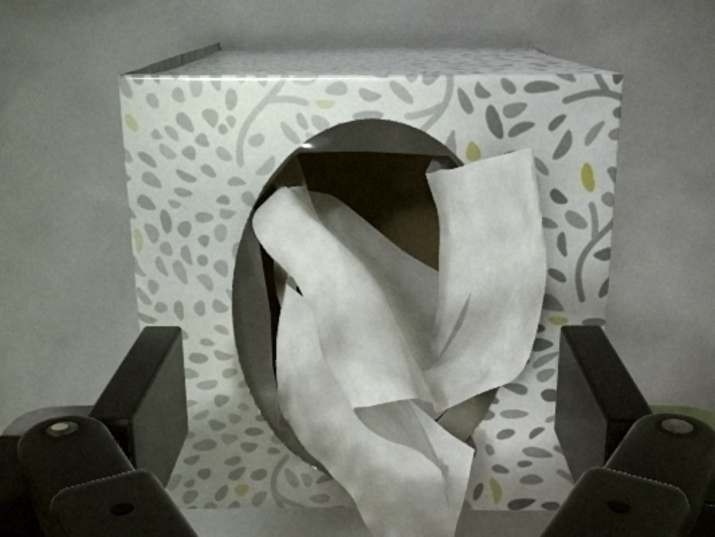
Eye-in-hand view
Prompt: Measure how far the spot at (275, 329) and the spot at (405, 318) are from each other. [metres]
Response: The Euclidean distance from the spot at (275, 329) to the spot at (405, 318) measures 0.119 metres.

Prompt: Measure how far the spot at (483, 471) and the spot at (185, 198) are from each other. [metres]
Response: The Euclidean distance from the spot at (483, 471) to the spot at (185, 198) measures 0.100 metres.

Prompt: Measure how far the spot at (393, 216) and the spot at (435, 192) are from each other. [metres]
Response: The Euclidean distance from the spot at (393, 216) to the spot at (435, 192) measures 0.122 metres.

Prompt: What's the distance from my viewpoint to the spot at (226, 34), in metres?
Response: In this image, the depth of the spot at (226, 34) is roughly 0.324 metres.

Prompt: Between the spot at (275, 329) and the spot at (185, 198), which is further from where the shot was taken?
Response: Measured from the camera, the farther of the spot at (185, 198) and the spot at (275, 329) is the spot at (275, 329).

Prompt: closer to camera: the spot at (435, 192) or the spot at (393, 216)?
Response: Out of the spot at (435, 192) and the spot at (393, 216), closest to the camera is the spot at (435, 192).

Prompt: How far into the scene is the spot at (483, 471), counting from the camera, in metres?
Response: From the viewpoint of this photo, the spot at (483, 471) is 0.228 metres away.

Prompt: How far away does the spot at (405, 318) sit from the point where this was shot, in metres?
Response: In this image, the depth of the spot at (405, 318) is roughly 0.231 metres.

